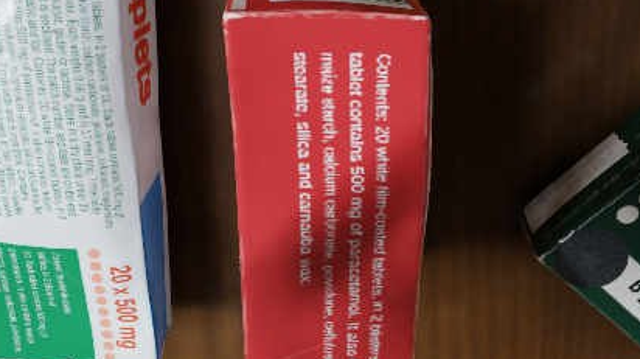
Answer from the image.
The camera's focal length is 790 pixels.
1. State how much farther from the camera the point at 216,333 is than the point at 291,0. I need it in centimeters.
10.9cm.
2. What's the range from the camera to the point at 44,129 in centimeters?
15.9cm.
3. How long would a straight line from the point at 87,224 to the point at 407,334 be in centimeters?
7.6cm.
